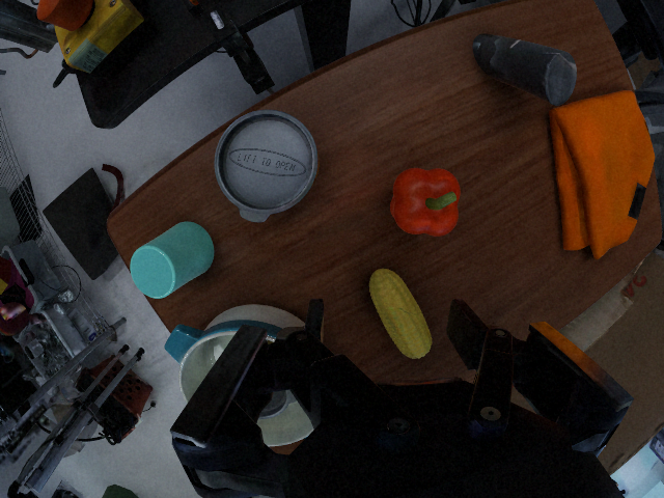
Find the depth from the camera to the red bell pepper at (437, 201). Approximately 6.9 inches
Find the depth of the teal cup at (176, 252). Approximately 7.8 inches
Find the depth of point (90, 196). Approximately 33.8 inches
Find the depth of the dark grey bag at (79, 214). Approximately 31.8 inches
